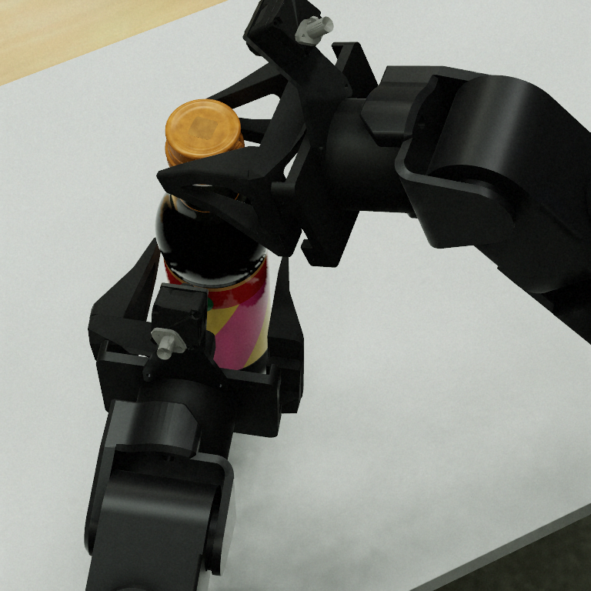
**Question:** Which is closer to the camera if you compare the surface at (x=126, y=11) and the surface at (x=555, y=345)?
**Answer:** surface at (x=555, y=345)

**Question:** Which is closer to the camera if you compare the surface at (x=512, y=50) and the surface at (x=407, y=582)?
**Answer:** surface at (x=407, y=582)

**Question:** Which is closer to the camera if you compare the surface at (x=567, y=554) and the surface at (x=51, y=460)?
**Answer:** surface at (x=51, y=460)

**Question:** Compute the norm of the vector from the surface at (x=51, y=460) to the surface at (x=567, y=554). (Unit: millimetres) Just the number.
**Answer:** 833

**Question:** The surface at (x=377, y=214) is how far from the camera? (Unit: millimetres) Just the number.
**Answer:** 1197

